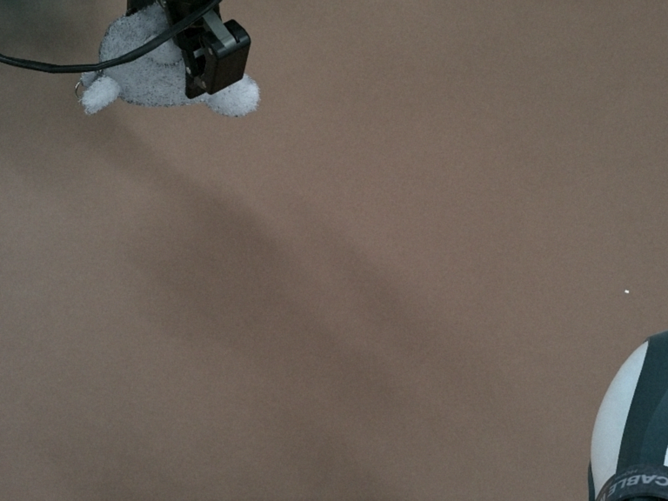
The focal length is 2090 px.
the point at column 137, row 345 observed depth: 1.5 m
measured depth of the point at column 36, row 212: 1.6 m
spatial distance the point at column 544, row 115 to the point at column 261, row 343: 0.3 m
depth to the point at column 261, row 343: 1.6 m
the point at column 544, row 115 distance from lens: 1.7 m
the point at column 148, row 287 camera distance: 1.6 m
distance camera to the point at column 237, row 373: 1.5 m
